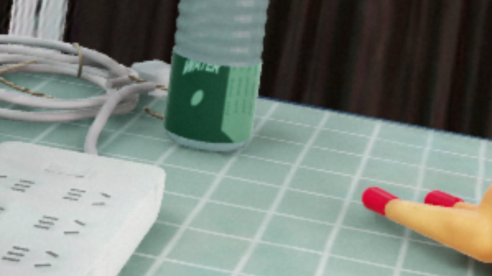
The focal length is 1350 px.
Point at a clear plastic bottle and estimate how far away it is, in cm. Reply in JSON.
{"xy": [216, 104], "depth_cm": 84.1}
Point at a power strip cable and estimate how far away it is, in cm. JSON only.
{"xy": [101, 120], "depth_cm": 84.5}
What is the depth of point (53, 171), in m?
0.680
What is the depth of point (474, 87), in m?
1.162
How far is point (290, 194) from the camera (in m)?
0.800
